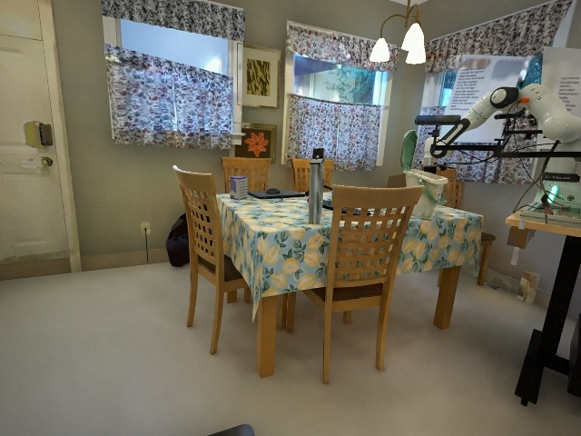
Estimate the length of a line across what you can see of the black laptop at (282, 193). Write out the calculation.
Physical size ≈ 34.9 cm
Edge pixels: (250, 195), (301, 192)
Apparent size = √((301 − 250)² + (195 − 192)²) = 51 px
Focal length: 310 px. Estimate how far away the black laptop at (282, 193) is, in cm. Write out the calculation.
Distance = focal length × physical size / apparent size = 310 × 34.9 / 51 = 212.1 cm
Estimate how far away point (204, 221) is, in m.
1.55
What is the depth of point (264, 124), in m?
2.84
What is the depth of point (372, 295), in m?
1.51
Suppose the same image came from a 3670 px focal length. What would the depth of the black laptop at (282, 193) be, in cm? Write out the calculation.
Distance = focal length × physical size / apparent size = 3670 × 34.9 / 51 = 2511.4 cm
